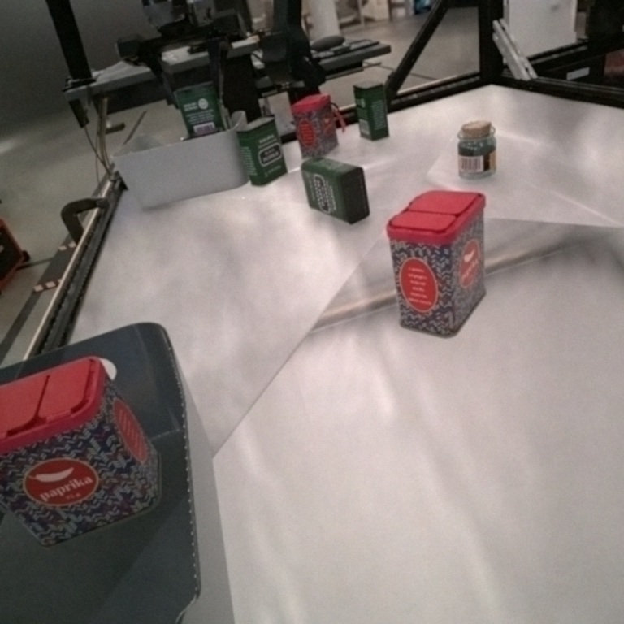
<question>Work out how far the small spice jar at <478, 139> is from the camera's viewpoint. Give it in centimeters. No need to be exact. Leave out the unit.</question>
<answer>51</answer>
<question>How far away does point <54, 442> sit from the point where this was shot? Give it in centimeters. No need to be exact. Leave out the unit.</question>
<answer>22</answer>
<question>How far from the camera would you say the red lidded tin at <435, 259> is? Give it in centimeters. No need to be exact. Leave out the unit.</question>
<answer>29</answer>
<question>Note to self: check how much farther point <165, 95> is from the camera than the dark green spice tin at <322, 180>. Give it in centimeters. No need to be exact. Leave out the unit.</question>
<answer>66</answer>
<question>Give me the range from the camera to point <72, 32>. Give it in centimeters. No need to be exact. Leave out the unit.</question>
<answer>105</answer>
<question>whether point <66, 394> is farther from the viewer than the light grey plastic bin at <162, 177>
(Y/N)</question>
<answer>N.</answer>
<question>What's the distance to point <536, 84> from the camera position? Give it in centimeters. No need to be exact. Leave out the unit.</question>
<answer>78</answer>
